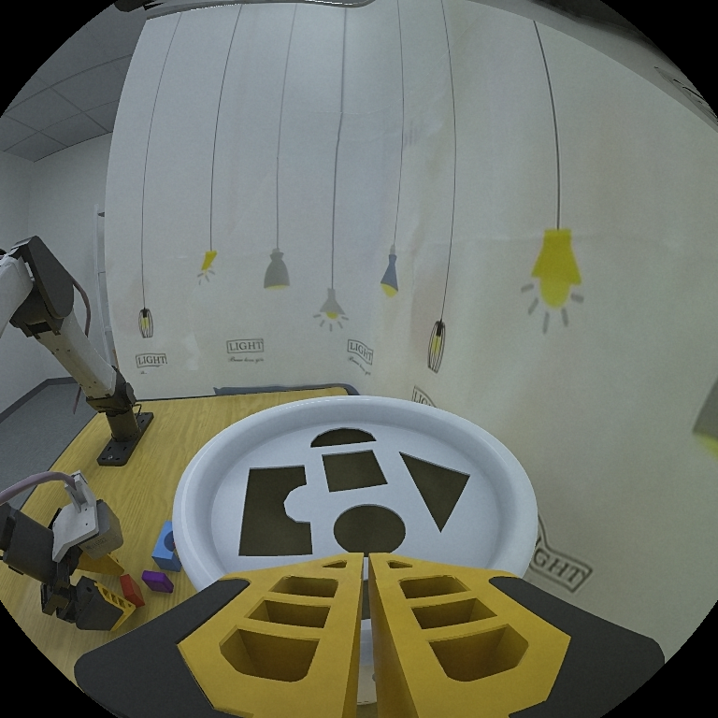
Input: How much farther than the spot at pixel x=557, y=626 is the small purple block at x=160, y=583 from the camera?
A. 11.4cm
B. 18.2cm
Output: B. 18.2cm
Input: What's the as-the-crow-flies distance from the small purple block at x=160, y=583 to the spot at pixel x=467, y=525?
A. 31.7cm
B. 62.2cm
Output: A. 31.7cm
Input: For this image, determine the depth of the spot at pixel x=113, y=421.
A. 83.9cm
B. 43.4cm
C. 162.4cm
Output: B. 43.4cm
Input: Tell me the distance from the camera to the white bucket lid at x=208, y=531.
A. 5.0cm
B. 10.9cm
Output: B. 10.9cm
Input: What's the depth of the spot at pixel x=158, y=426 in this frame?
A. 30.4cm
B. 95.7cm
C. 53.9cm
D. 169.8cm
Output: C. 53.9cm
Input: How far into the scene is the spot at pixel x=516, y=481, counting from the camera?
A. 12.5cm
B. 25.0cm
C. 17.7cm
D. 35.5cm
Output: A. 12.5cm
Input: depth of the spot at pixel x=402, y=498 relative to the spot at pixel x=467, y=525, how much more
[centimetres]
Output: 2.1cm
